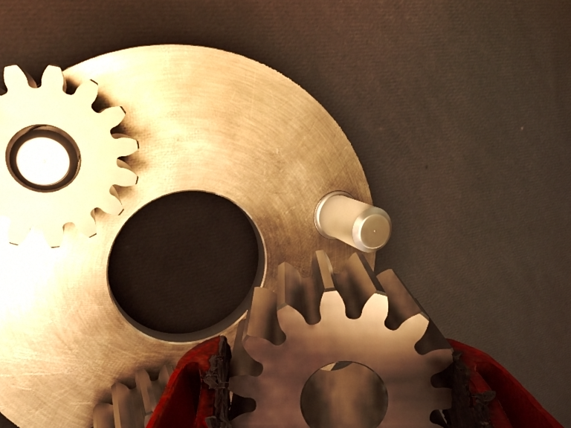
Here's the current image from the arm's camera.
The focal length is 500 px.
Prompt: What's the distance to the gear at <68, 204> from the camera position?
Response: The camera is 117 millimeters from the gear at <68, 204>.

Prompt: The spot at <261, 203> is how far from the camera?
Response: It's roughly 164 millimeters from the lens.

Prompt: whats closer to the camera the spot at <295, 361> or the spot at <445, 22>
Response: Pretty sure it's the spot at <295, 361>.

Prompt: Is the spot at <168, 386> more in the foreground than the spot at <39, 182>?
Response: Yes.

Prompt: Depth reading at the spot at <147, 394>?
Response: Looks like 143 millimeters.

Prompt: From the camera's point of view, is the spot at <389, 234> more than 290 millimeters away?
Response: No.

Prompt: Say how far the spot at <261, 203> is from the gear at <68, 204>.
Response: Roughly 64 millimeters.

Prompt: Straight-line distance, the spot at <39, 182> to the spot at <389, 234>?
Response: Somewhere around 98 millimeters.

